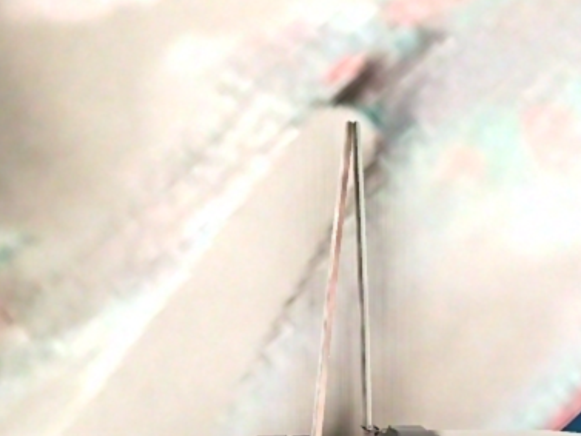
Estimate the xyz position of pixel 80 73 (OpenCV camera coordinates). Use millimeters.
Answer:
(-33, -23, 109)

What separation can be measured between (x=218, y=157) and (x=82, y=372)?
39mm

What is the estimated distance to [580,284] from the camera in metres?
0.098

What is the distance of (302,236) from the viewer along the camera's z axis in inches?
4.05

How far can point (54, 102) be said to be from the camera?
109 millimetres

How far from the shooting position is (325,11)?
10.6 cm

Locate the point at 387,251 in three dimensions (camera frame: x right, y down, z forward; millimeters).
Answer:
(15, 5, 101)

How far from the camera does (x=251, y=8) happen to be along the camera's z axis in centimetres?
10.7

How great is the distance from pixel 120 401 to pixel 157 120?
4.4cm

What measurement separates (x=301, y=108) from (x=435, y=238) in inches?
1.16

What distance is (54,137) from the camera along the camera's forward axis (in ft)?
0.355

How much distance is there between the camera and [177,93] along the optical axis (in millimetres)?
107

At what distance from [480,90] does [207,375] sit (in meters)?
0.062

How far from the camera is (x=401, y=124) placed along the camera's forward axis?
4.04 inches

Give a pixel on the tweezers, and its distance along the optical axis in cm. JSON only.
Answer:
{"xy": [349, 136], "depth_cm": 9.4}
